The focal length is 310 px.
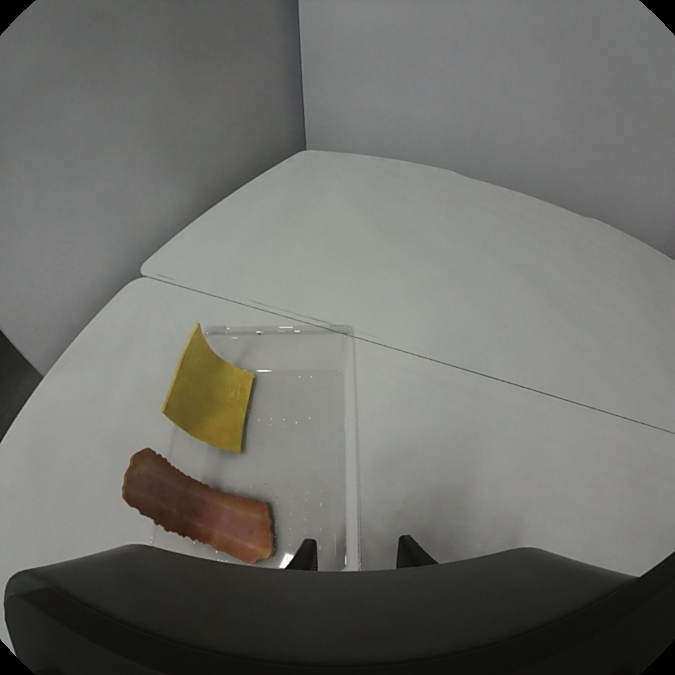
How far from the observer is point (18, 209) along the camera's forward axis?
0.199 metres

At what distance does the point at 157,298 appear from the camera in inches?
14.55

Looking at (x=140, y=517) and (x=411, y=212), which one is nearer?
(x=140, y=517)

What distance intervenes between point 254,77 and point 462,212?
20.35 inches

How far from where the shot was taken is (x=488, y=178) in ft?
2.127

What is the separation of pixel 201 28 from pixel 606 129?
0.851 metres

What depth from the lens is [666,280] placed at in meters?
0.416

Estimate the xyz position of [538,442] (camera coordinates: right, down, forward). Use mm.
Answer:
(185, 97, 235)

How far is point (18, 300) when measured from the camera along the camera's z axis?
233 millimetres

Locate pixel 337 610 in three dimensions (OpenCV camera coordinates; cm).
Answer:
(0.0, 2.6, 2.2)

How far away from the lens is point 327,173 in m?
0.626

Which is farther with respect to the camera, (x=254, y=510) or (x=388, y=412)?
(x=388, y=412)

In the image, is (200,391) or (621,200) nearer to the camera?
(200,391)

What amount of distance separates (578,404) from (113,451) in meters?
0.473

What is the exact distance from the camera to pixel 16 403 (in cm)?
102.7

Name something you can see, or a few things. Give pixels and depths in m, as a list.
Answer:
- yellow cheese slice (202,378): 0.241 m
- bacon slice (212,512): 0.198 m

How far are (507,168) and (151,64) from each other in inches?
30.10

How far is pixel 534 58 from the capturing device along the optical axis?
379mm
